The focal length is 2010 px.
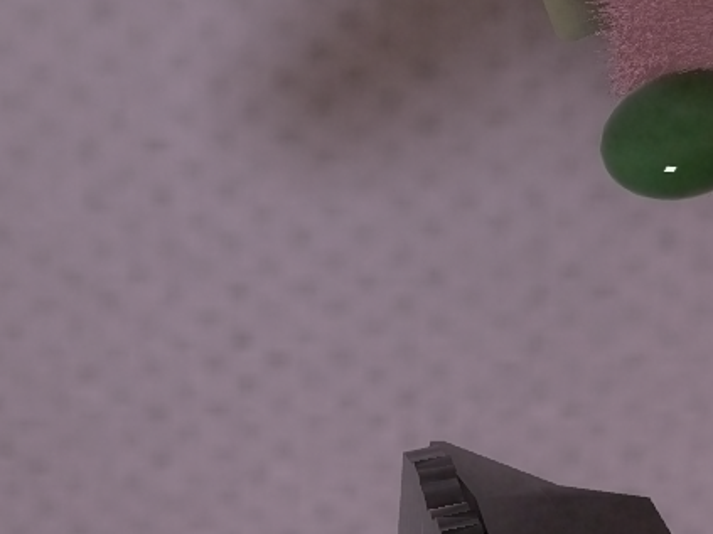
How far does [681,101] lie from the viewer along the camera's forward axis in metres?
0.169

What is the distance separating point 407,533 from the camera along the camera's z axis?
15.4 cm

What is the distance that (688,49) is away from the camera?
17.5cm

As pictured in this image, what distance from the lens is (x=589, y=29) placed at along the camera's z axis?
0.196 meters

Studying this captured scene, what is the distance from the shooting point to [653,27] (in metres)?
0.178

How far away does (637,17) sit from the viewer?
0.176 m
